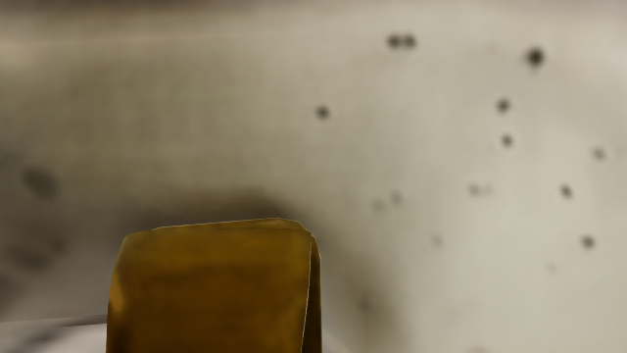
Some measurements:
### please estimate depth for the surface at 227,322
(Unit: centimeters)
8.5 cm

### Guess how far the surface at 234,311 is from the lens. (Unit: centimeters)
8.6 cm

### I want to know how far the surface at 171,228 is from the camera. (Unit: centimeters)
10.1 cm

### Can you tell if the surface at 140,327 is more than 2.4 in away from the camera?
Yes

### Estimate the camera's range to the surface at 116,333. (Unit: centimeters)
8.4 cm

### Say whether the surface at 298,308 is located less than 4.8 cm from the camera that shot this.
No

